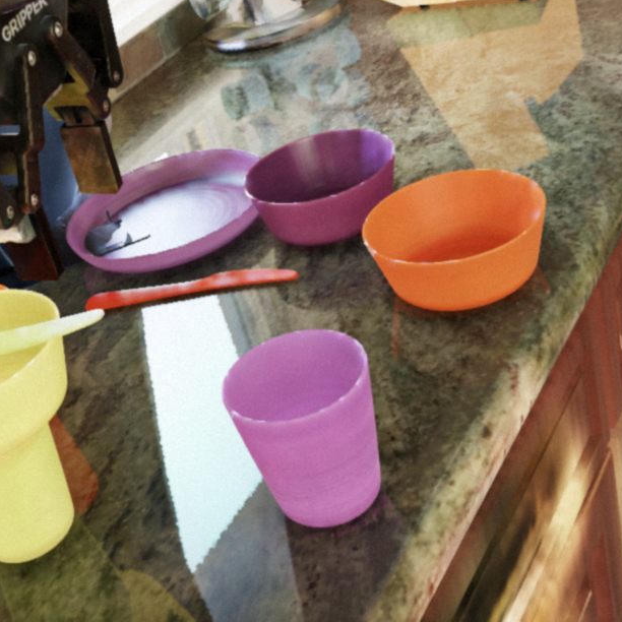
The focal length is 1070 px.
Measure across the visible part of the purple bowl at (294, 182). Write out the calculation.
True size ≈ 10.6 cm
Edge pixels: (254, 206), (393, 171)
Size in pixels = √((393 − 254)² + (206 − 171)²) = 143 px
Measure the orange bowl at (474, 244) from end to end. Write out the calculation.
True size ≈ 10.5 cm
Edge pixels: (376, 261), (543, 219)
Size in pixels = √((543 − 376)² + (261 − 219)²) = 172 px
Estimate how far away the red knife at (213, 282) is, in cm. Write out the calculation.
True size ≈ 16.7 cm
Edge pixels: (86, 302), (293, 270)
Size in pixels = √((293 − 86)² + (302 − 270)²) = 209 px
Depth = focal length × true size / size in pixels = 1070 × 16.7 / 209 = 85.5 cm
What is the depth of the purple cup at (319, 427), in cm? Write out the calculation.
True size ≈ 10.3 cm
Edge pixels: (274, 337), (362, 513)
Size in pixels = √((362 − 274)² + (513 − 337)²) = 197 px
Depth = focal length × true size / size in pixels = 1070 × 10.3 / 197 = 55.9 cm
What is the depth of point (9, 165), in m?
0.448
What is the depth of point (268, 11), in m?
1.249
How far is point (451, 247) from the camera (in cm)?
75.3
